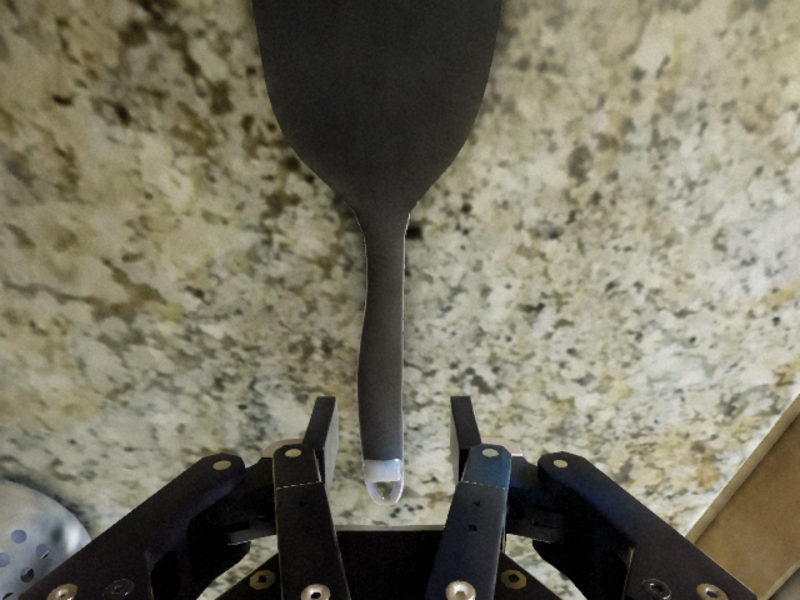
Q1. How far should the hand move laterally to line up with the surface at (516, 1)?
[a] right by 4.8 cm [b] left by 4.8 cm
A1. a

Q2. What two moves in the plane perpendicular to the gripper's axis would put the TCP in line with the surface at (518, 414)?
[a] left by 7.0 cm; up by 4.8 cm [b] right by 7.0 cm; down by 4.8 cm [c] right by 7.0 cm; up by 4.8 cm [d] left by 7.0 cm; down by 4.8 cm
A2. b

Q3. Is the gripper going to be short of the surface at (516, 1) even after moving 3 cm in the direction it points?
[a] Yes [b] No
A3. a

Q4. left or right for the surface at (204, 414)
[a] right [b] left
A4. b

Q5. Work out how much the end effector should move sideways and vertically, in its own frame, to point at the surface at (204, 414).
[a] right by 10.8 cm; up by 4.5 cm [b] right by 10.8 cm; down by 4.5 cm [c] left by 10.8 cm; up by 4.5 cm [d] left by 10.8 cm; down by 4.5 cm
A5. d

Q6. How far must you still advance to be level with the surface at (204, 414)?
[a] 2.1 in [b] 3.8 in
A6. b

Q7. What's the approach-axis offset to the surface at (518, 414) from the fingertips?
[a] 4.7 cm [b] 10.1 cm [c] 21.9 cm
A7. b

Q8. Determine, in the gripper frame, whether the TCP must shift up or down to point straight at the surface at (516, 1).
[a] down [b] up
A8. b

